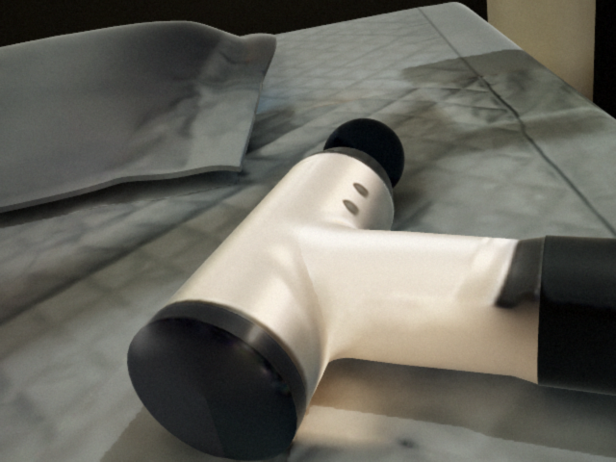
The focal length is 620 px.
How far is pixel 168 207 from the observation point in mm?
411

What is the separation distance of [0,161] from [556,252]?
40.6cm

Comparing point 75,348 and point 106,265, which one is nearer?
point 75,348

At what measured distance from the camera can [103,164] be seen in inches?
17.53

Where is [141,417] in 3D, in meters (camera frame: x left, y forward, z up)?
(0.063, 0.235, -0.070)

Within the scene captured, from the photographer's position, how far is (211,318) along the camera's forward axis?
0.183 metres

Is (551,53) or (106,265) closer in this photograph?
(106,265)

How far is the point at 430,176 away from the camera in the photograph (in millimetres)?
380

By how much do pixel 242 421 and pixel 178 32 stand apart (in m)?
0.453

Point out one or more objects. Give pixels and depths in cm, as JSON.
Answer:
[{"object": "massage gun", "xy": [250, 389], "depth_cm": 18.6}, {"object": "pillow", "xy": [86, 128], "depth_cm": 46.1}]

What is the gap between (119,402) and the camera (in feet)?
0.806

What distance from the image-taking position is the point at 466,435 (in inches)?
7.86

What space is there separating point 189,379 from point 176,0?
841mm

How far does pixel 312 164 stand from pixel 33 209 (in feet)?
0.884

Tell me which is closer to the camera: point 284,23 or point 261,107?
point 261,107

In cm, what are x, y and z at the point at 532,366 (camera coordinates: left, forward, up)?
(-6.9, 19.3, -4.2)

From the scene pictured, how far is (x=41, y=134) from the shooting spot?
1.521 feet

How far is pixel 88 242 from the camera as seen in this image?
0.387 m
